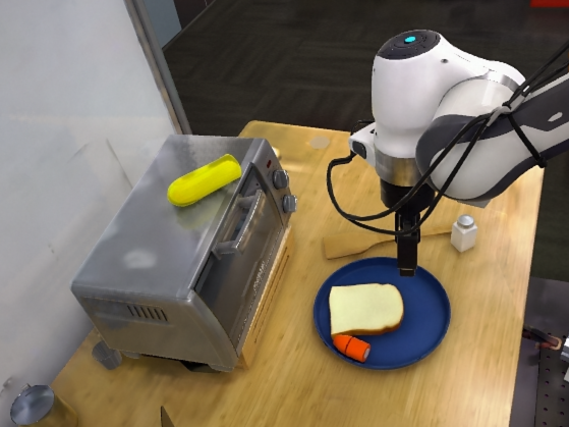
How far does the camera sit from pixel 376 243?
111.4cm

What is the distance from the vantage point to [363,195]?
48.76 inches

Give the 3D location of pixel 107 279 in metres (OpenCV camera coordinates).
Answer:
(-0.261, 0.098, 0.824)

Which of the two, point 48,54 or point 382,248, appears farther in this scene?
point 382,248

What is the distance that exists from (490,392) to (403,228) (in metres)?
0.329

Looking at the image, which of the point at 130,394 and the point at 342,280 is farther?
the point at 342,280

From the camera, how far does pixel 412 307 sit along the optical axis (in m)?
0.994

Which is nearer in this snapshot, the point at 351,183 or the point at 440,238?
the point at 440,238

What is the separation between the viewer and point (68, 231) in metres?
1.048

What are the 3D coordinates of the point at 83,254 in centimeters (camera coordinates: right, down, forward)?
(-39.1, 8.0, 109.0)

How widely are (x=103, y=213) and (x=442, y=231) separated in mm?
689

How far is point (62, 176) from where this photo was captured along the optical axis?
1021mm

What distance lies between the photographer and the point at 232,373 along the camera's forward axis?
956mm

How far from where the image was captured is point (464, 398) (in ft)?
2.810

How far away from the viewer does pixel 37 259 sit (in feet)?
3.236

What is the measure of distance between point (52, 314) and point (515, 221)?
0.922 meters

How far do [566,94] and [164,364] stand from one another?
79.0cm
